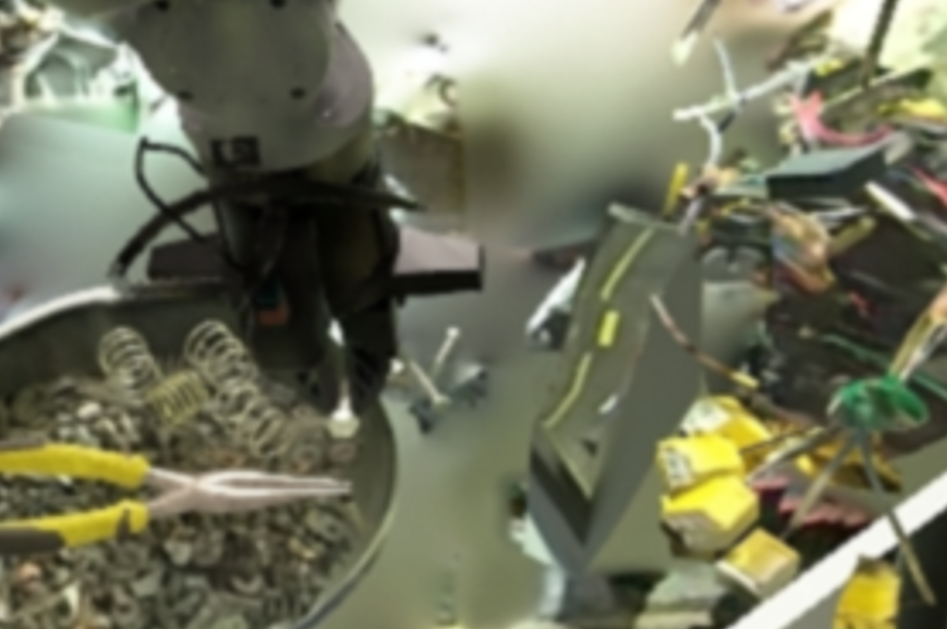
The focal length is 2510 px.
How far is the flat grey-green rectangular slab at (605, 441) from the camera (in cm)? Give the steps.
True span ≈ 17.5 cm
Edge pixels: (566, 570), (673, 223)
Span in pixels = √((673 − 566)² + (570 − 223)²) = 363 px
Distance = focal length × true span / span in pixels = 2510 × 17.5 / 363 = 121.0 cm
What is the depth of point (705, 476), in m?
1.135
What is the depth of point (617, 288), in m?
1.192
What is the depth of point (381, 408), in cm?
122.1
